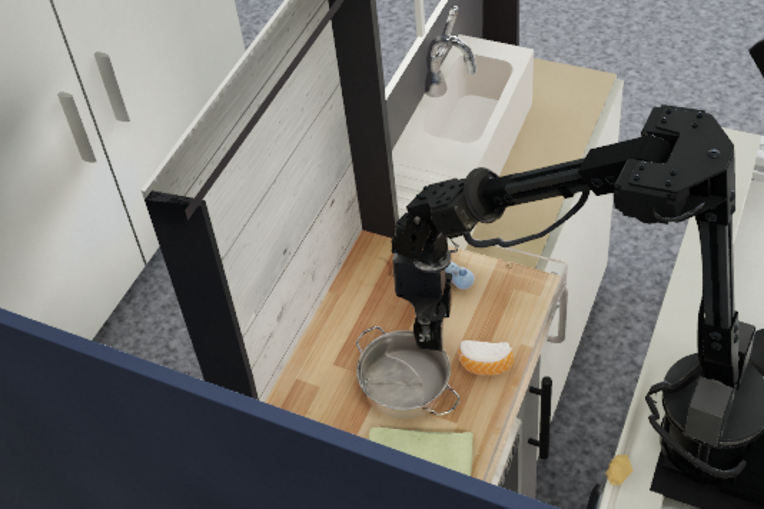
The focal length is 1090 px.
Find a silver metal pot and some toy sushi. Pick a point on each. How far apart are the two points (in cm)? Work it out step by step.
Silver metal pot: at (405, 392), depth ≈ 114.6 cm
Toy sushi: at (484, 362), depth ≈ 113.2 cm
Offset in the image plane ≈ 8.7 cm
Depth offset = 114.6 - 113.2 = 1.4 cm
Straight-line distance = √(offset in the image plane² + depth offset²) = √(8.7² + 1.4²) = 8.8 cm
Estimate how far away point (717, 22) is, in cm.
232.8
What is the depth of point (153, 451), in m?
0.940
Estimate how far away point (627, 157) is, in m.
0.850
